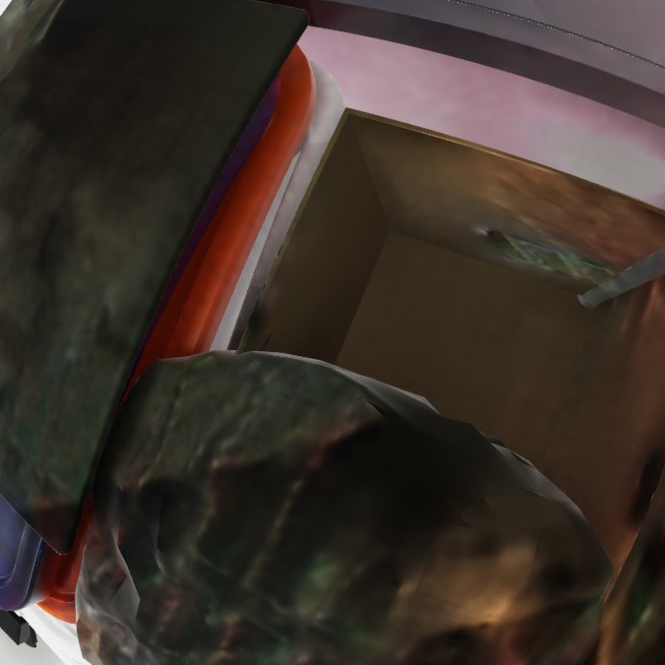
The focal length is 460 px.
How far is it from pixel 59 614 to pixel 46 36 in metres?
0.396

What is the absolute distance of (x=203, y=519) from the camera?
0.639 feet

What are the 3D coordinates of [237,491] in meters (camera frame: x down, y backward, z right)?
(0.069, -0.187, -0.041)

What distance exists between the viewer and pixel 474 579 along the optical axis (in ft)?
0.549

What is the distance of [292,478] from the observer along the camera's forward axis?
0.593ft

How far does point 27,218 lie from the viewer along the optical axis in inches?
8.45

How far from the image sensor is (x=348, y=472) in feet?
0.582

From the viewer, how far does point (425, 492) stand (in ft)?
0.596

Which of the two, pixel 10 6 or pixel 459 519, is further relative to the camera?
pixel 10 6

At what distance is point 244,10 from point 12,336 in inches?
8.61

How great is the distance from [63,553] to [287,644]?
12.1 cm

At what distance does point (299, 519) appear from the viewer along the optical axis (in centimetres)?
17.8

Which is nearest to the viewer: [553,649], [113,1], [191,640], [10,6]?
[553,649]

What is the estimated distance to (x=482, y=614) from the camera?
160 mm

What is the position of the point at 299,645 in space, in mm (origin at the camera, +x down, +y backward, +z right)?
(143, -173, -17)

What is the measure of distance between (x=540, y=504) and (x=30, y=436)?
245mm

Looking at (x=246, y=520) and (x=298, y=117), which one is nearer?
(x=246, y=520)
